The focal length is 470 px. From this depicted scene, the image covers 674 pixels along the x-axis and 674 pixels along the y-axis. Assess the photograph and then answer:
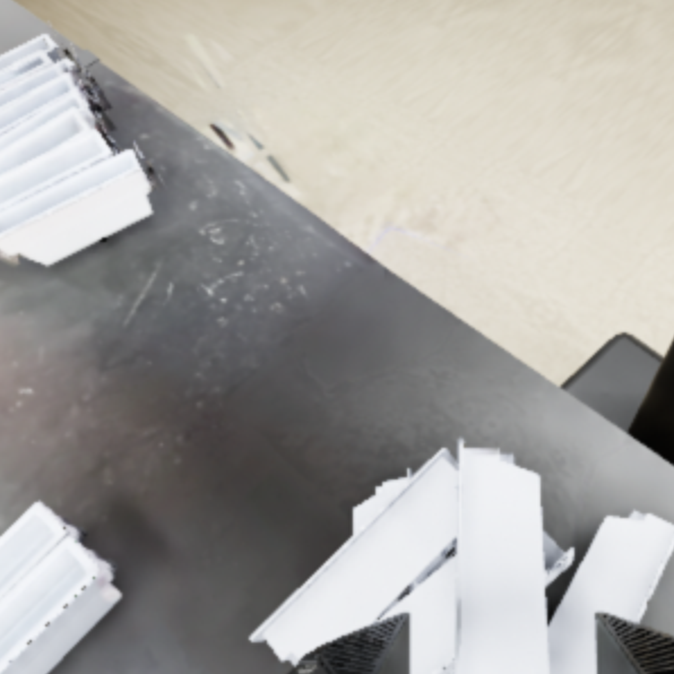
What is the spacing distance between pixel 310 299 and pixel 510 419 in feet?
0.646

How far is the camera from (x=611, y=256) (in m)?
1.415

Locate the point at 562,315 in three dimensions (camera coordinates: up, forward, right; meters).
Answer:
(0.075, 1.361, 0.724)

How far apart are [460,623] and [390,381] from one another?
200mm

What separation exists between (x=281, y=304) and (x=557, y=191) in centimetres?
157.6

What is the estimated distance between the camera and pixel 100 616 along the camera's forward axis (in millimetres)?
328

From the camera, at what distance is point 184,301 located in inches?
18.46

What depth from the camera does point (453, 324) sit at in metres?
0.359

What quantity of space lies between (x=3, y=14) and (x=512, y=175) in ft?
4.612

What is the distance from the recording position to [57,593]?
1.064ft

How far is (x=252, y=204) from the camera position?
1.686 ft

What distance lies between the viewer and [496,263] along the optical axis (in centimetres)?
156.5

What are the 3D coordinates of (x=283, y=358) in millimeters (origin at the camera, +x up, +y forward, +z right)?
(-21, 398, -27)

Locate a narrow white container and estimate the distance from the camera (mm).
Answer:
[82, 200], 513 mm

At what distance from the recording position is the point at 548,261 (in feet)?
4.904
